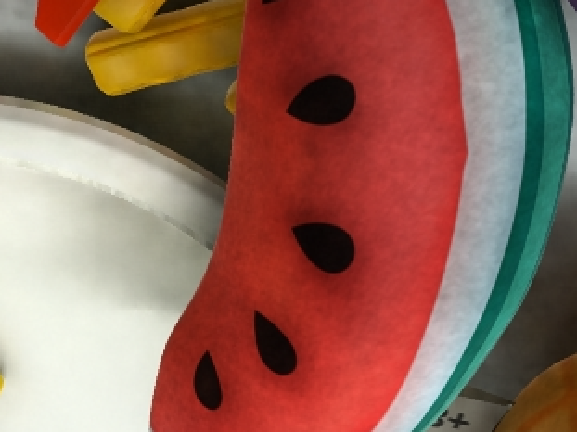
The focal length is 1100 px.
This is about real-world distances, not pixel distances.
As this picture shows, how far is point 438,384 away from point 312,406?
2.1cm

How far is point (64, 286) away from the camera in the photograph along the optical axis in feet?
0.832

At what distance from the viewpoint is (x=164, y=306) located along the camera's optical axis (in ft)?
0.832

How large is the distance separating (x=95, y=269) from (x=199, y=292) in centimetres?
5.3

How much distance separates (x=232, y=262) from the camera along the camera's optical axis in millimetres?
193

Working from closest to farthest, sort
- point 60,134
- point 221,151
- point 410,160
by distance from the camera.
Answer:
point 410,160
point 60,134
point 221,151

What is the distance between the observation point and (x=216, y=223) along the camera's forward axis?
0.710ft

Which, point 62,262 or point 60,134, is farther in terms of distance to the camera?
point 62,262

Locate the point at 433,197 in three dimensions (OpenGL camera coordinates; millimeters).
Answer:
(22, 3, -171)

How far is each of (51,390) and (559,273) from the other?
0.126 metres

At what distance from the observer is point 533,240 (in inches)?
7.13

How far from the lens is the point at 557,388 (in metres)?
0.216

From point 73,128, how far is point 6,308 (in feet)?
0.228

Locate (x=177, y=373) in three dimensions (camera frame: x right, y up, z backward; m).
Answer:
(-0.021, -0.030, -0.208)

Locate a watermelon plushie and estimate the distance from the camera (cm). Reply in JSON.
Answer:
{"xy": [355, 125], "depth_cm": 17.0}

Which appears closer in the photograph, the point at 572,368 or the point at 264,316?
the point at 264,316

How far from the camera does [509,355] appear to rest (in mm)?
254

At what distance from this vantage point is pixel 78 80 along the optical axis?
8.84 inches
